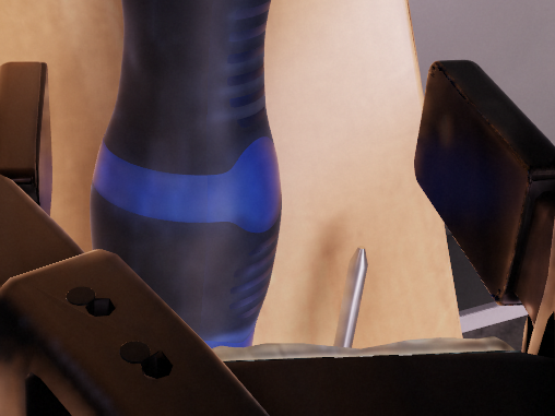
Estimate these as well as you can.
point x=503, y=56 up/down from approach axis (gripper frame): 107 millimeters down
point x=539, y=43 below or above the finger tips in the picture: above
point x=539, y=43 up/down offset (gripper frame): 101 millimeters down
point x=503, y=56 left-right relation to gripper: right
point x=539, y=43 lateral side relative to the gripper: right
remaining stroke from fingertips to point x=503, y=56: 263 millimeters
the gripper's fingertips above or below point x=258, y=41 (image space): below
